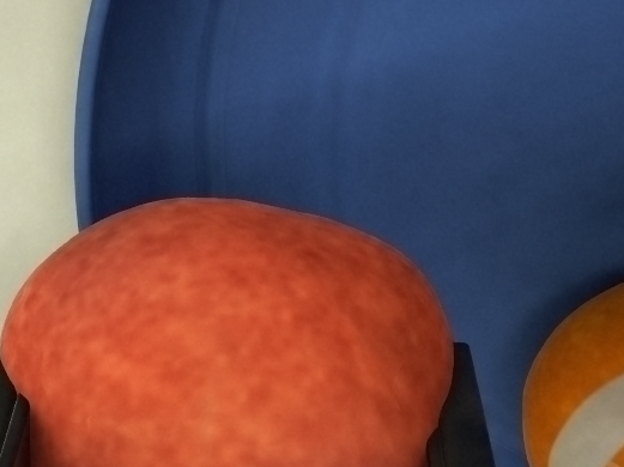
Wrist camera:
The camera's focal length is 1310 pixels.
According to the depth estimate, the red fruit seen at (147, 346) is 5.3 inches from the camera.
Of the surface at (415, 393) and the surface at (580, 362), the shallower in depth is the surface at (415, 393).
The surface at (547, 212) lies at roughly 9.4 inches from the camera.
